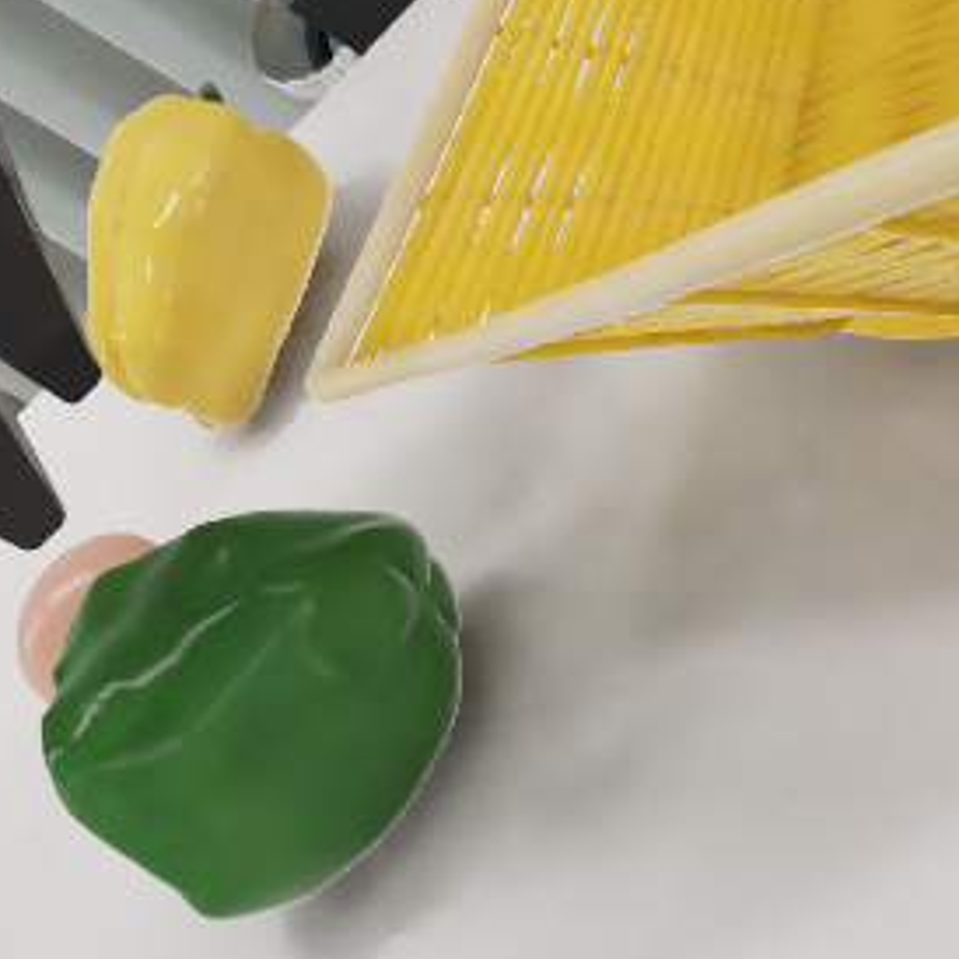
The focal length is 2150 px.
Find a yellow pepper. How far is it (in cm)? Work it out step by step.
Pixel: (225, 197)
Edge pixels: (132, 398), (245, 119)
Apparent size = √((245 − 132)² + (398 − 119)²) = 301 px
Real size ≈ 9.3 cm
Distance from the camera = focal length × real size / apparent size = 2150 × 9.3 / 301 = 66.4 cm
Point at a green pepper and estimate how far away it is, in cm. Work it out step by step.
Pixel: (267, 743)
Edge pixels: (127, 860), (386, 511)
Apparent size = √((386 − 127)² + (860 − 511)²) = 435 px
Real size ≈ 9.5 cm
Distance from the camera = focal length × real size / apparent size = 2150 × 9.5 / 435 = 47.0 cm
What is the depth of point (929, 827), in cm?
35.0
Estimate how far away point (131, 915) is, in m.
0.575
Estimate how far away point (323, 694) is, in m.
0.456
